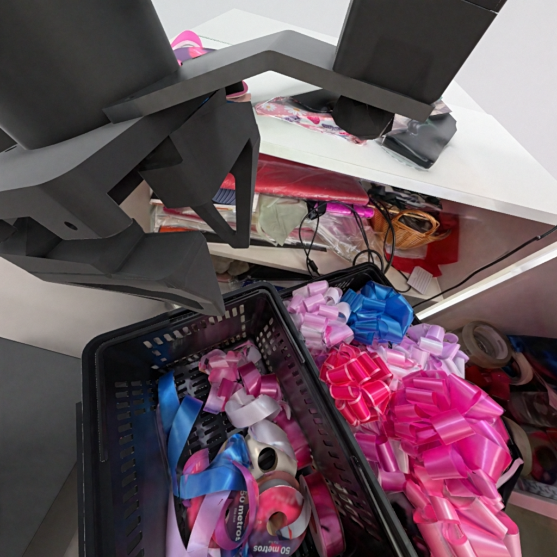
How far does the large hot pink bow at (441,440) lie from the point of view of this shot in millimeters?

261 mm

In three-dimensional space, how far apart are the standing pink ribbon spool at (317,490) and the spot at pixel (109,444) in millimeters?

316 mm

For the spot at pixel (371,243) and the loose pink ribbon curls at (226,378), which is farther from the camera?

the spot at pixel (371,243)

distance from the blue bow at (387,318) to the black plastic basket at (107,357) in millimeters?

456 mm

From where this photo was taken, how far away is the loose blue ribbon at (215,482) in millimeters?

337 mm

